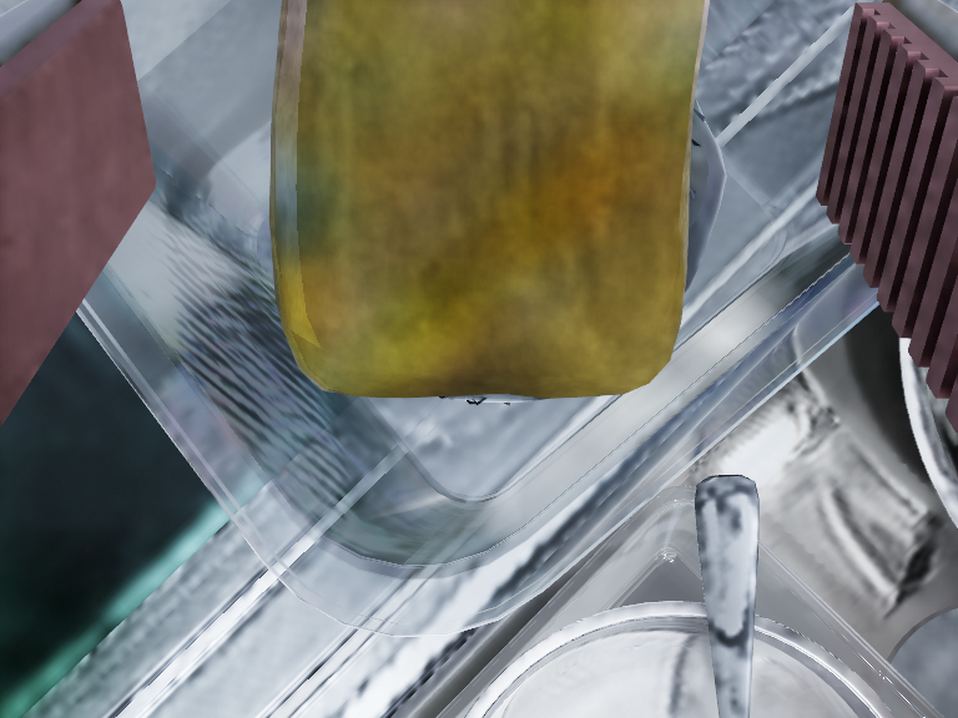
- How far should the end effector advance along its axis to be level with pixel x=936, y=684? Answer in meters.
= 0.120
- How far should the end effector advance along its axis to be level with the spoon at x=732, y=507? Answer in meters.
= 0.110
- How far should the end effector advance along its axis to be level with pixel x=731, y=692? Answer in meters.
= 0.090
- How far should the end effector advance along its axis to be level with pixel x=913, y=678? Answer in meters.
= 0.120
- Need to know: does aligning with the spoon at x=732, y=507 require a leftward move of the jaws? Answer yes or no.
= No.
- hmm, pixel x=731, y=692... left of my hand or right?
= right
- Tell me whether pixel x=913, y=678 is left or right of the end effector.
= right
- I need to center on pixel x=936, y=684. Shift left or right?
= right
